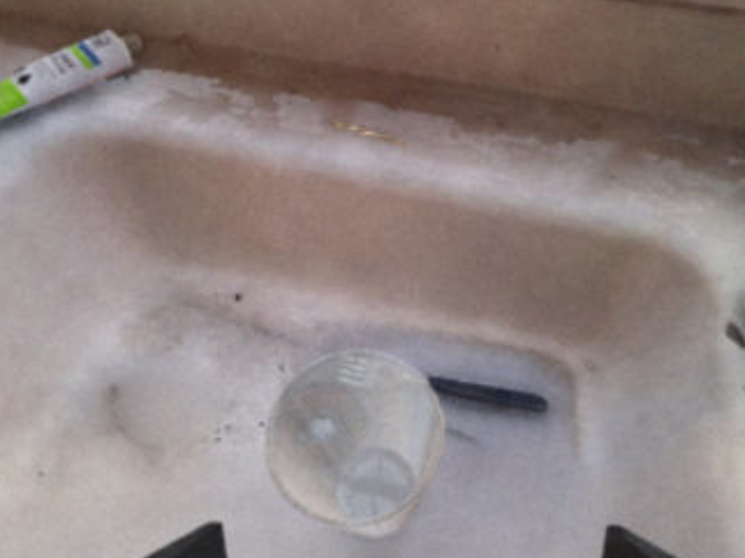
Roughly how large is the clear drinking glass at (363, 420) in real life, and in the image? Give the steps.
Physical size ≈ 6.8 cm
Endpoints: (314, 519), (395, 357)
Size in pixels = √((395 − 314)² + (519 − 357)²) = 181 px
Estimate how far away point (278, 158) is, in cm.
30.7
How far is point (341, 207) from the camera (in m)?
0.322
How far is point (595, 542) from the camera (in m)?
0.276
